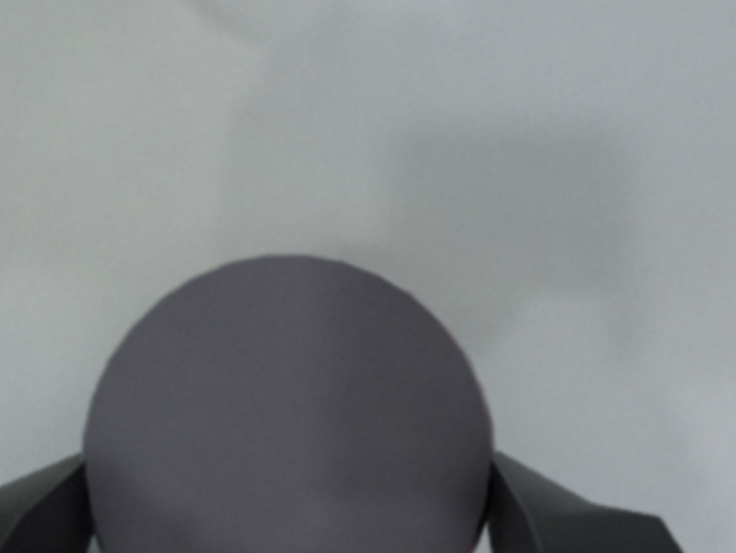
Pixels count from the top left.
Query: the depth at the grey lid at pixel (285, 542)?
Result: 12.3 centimetres
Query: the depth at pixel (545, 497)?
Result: 11.0 centimetres
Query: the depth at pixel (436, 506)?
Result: 12.5 centimetres
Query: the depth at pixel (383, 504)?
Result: 12.5 centimetres
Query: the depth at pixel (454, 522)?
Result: 12.5 centimetres
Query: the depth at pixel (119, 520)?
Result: 12.3 centimetres
